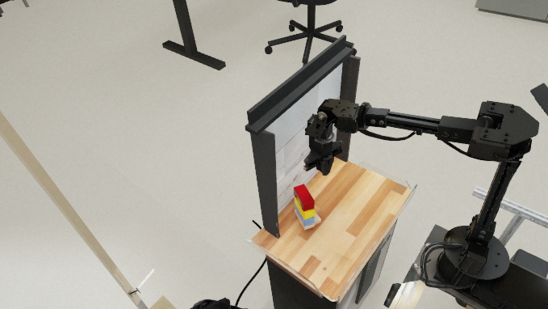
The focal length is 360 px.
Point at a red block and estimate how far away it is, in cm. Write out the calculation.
Position in the image: (308, 205)
Edge pixels: (297, 186), (310, 209)
Apparent size = √((310 - 297)² + (209 - 186)²) = 26 px
True size ≈ 6.6 cm
Depth = focal length · true size / apparent size = 360 · 6.6 / 26 = 91.4 cm
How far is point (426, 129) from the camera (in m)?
0.581
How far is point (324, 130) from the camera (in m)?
0.701
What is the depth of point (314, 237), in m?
0.925
